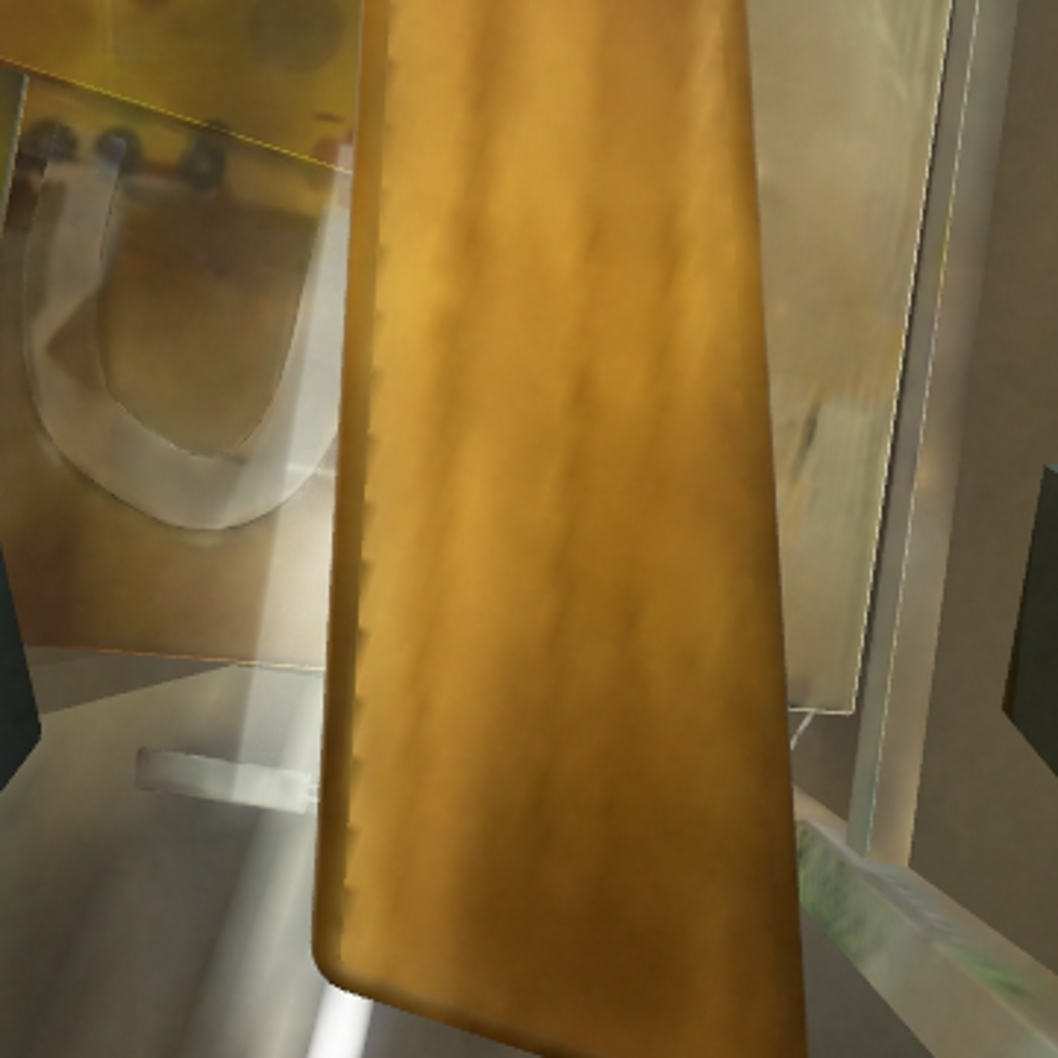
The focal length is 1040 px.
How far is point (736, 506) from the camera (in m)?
0.082
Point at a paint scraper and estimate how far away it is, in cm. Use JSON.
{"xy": [606, 174], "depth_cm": 8.4}
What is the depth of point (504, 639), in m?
0.082
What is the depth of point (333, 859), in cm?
8.1
